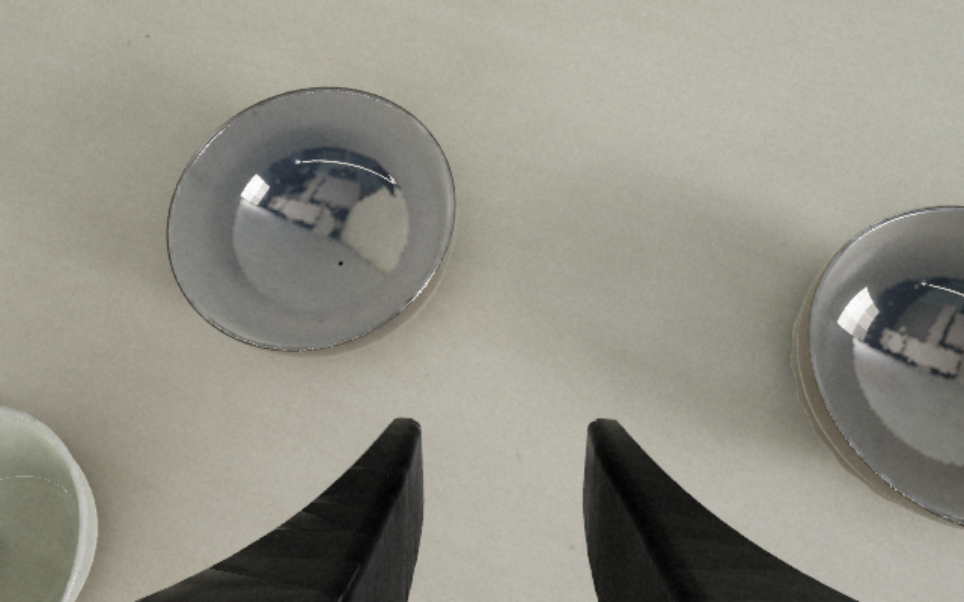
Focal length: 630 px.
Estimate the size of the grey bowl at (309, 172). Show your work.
Real span ≈ 14.2 cm
Edge pixels: (167, 222), (456, 222)
Span in pixels = 456 − 167 = 289 px
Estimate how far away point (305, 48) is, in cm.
42.3
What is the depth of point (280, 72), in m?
0.418
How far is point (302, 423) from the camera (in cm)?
34.2
